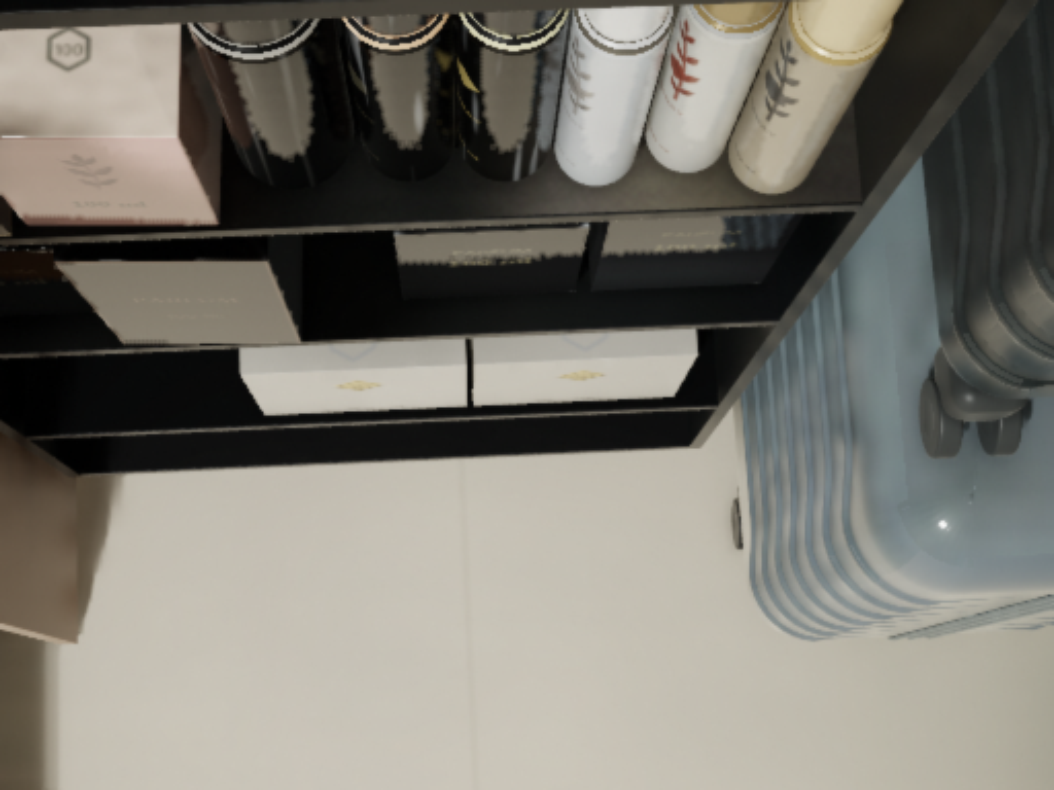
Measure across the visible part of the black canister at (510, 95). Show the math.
Real size ≈ 4.6 cm
Opposite edges: (457, 95), (557, 95)
Size in pixels = 557 - 457 = 100 px
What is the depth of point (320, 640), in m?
1.695
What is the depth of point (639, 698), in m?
1.695
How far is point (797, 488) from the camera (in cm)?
134.9
